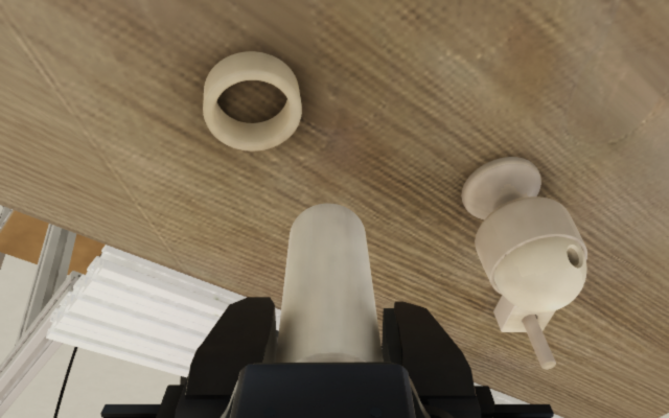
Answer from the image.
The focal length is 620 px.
<question>At what distance from the camera does the wooden ball at (553, 284) appear? I need it in meters. A rough figure will do.</question>
<answer>0.27</answer>
<question>What's the distance from my viewpoint to the surface at (134, 72)? I need it in meters. A rough figure will do.</question>
<answer>0.26</answer>
<question>The light wooden ring at (239, 132) and the tall thick wooden cylinder at (332, 271): which of them is farther from the lens?</question>
<answer>light wooden ring</answer>
<question>Between the surface at (233, 40) and the wooden egg cup at (494, 182), what's closest to the camera?</question>
<answer>surface at (233, 40)</answer>
<question>Distance from camera: which is greater, the surface at (358, 346) or the thin wooden cylinder at (548, 362)?</question>
<answer>thin wooden cylinder at (548, 362)</answer>
<question>Assess if the surface at (523, 296) is at a larger distance from the camera than the surface at (433, 319). Yes or no?</question>
<answer>yes</answer>
